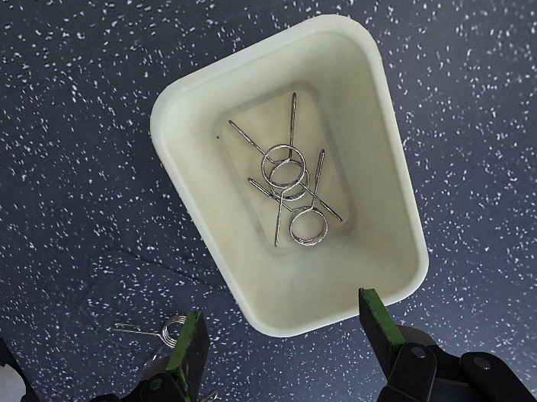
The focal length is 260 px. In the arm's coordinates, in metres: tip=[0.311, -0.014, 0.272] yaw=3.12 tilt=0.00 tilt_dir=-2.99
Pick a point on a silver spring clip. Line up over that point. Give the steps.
Silver spring clip: pixel (308, 242)
Where the gripper would land: (271, 193)
Offset right in the picture ~ 0.047 m
Offset up in the picture ~ -0.081 m
Picture right, in the arm's axes = (cos(yaw), sin(yaw)) = (cos(3.12), sin(3.12)) = (-1.000, 0.022)
Picture up, in the arm's axes = (-sin(yaw), cos(yaw)) = (-0.022, -1.000)
Move = offset right * picture right + offset up * picture up = 0.047 * (-1.000, 0.022) + (-0.081) * (-0.022, -1.000) = (-0.045, 0.082) m
New position = tip + move = (0.311, -0.014) + (-0.045, 0.082) = (0.266, 0.068) m
Length of the move = sqrt((-0.045)**2 + 0.082**2) = 0.094 m
Lined up to begin with (within 0.02 m)? 0.094 >= 0.02, so no
